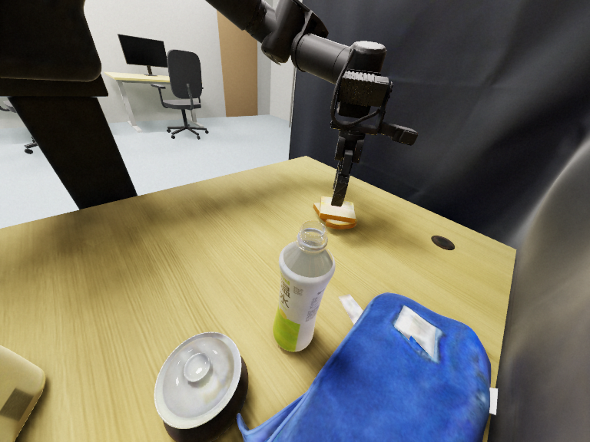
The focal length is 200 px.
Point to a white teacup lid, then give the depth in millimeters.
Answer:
[186,398], 203 millimeters

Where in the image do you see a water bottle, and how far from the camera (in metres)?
(316, 268), 0.202 metres

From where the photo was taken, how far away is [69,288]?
0.345 metres

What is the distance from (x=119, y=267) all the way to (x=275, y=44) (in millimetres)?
618

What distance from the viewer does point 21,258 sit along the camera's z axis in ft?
1.254

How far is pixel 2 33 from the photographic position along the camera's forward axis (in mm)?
312

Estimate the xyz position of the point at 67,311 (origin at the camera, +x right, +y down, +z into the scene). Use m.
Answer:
(-0.353, 0.141, 0.315)

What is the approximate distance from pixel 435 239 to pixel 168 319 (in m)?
0.641

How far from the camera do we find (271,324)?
1.089 ft

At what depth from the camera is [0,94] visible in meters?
0.399

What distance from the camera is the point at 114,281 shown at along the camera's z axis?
0.365m

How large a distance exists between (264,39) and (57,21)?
0.389m

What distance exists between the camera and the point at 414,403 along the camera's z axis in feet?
0.782

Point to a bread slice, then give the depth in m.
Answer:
(333, 212), 0.536 m

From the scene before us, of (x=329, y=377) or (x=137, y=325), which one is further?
(x=137, y=325)

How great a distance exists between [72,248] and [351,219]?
611 mm

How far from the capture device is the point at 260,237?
1.629 feet

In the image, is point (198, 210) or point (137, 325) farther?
point (198, 210)

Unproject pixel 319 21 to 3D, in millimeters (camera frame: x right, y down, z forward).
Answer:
(62, -495, 502)
